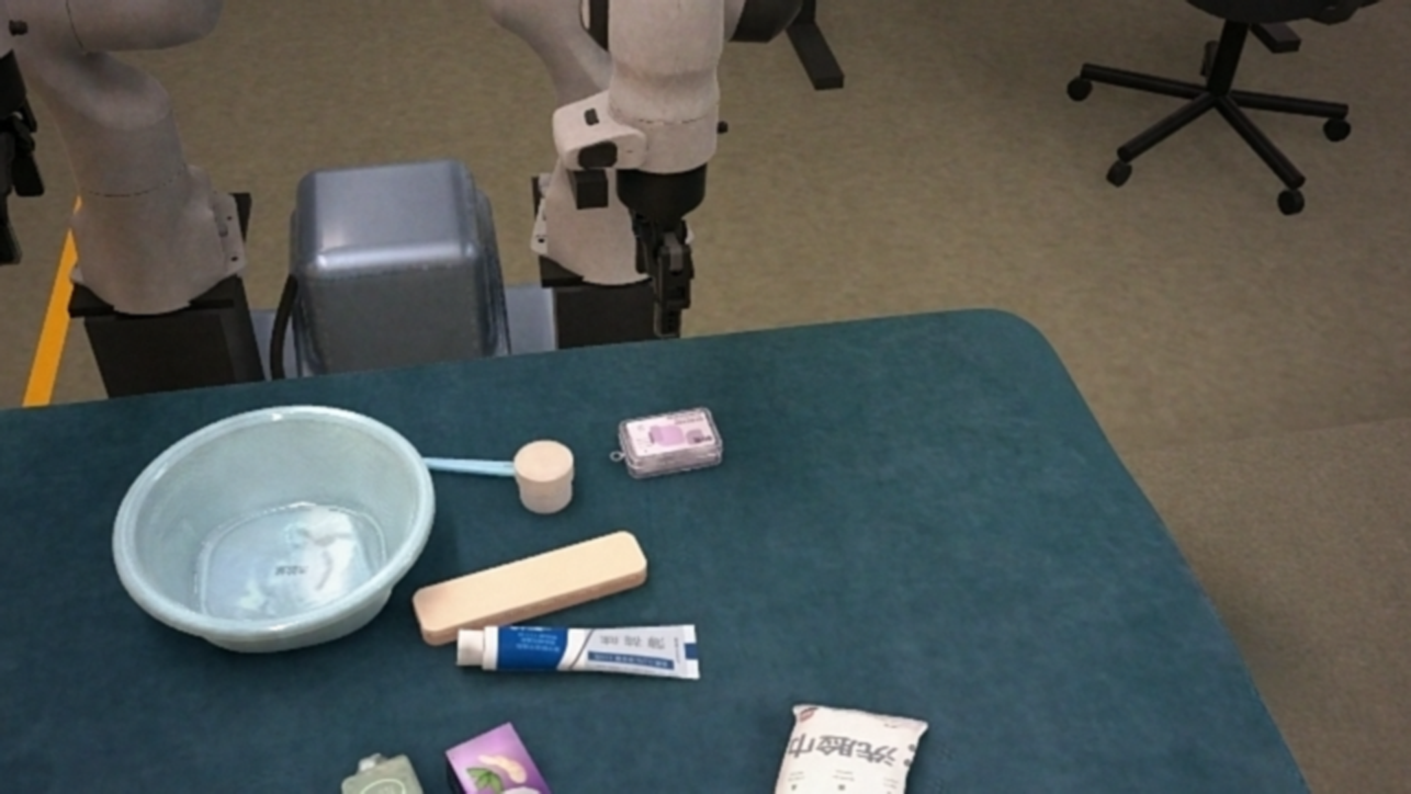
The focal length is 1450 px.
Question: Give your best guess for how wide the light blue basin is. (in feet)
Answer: The real-world width of the light blue basin is close to 0.9 feet.

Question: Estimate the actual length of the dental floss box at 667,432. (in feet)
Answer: Taking its longest dimension, the dental floss box at 667,432 measures about 0.3 feet.

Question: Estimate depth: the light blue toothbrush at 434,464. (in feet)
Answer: The camera is separated from the light blue toothbrush at 434,464 by 4.5 feet.

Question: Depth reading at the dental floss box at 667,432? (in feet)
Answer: The dental floss box at 667,432 sits 4.6 feet from the camera.

